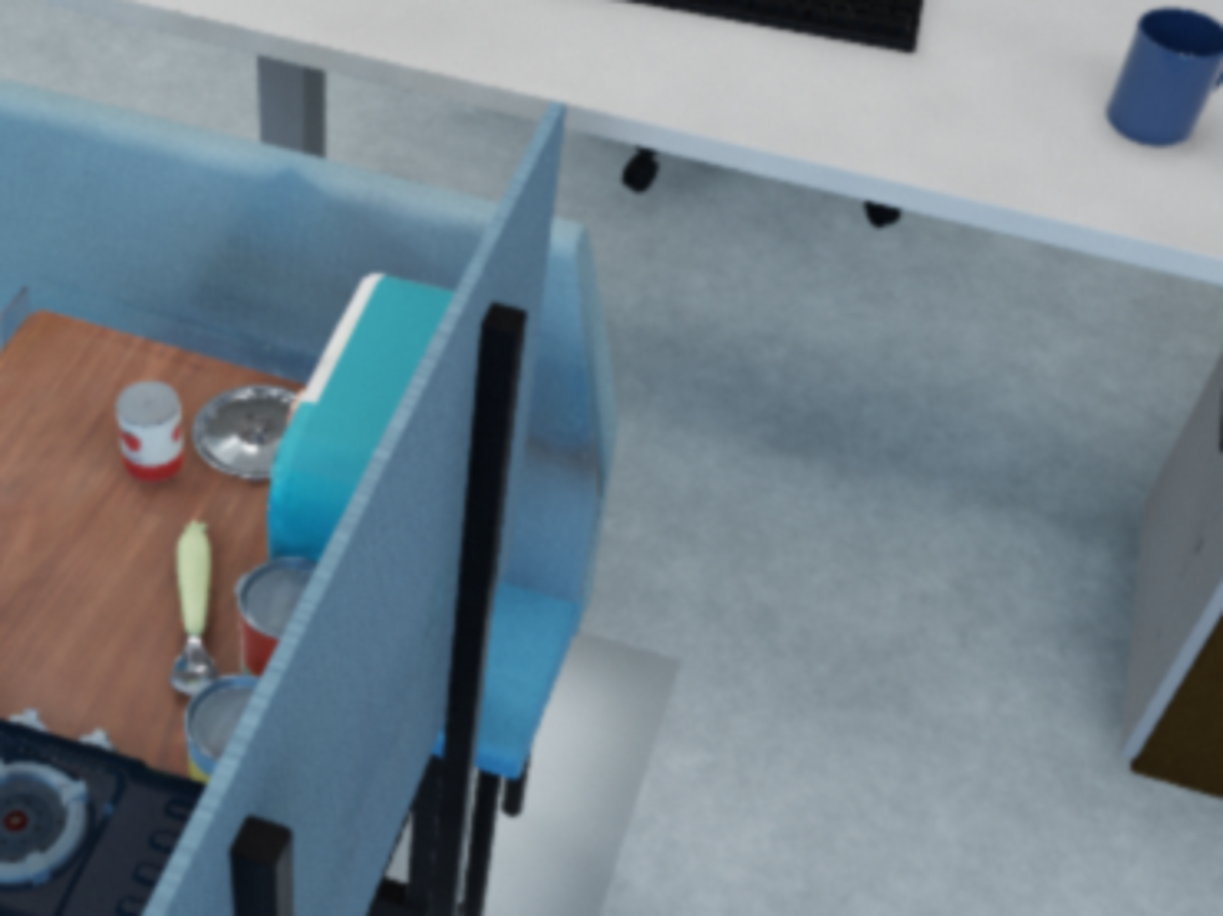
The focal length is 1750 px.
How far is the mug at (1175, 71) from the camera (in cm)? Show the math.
Physical span ≈ 12.0 cm
Edge pixels: (1147, 144), (1199, 13)
Span in pixels = √((1199 − 1147)² + (144 − 13)²) = 141 px
Distance = focal length × physical span / span in pixels = 1750 × 12.0 / 141 = 148.9 cm
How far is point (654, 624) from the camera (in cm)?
209.5
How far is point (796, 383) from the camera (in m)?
2.392
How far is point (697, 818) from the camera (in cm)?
191.3
